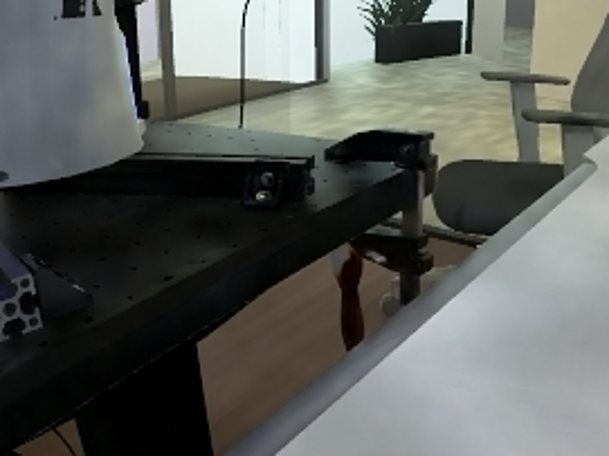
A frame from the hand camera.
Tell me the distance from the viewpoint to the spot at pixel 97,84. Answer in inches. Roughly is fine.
approx. 18 inches

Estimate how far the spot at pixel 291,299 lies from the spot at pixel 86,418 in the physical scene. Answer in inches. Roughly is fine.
approx. 64 inches

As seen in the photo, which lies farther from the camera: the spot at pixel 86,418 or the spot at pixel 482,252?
the spot at pixel 482,252

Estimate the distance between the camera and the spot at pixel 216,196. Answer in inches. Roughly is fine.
approx. 21 inches

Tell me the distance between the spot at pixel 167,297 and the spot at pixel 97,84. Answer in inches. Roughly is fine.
approx. 6 inches

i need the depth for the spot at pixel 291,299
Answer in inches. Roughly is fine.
approx. 82 inches

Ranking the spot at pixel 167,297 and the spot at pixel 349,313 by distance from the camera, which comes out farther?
the spot at pixel 349,313

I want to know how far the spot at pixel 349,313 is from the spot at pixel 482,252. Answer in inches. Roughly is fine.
approx. 6 inches

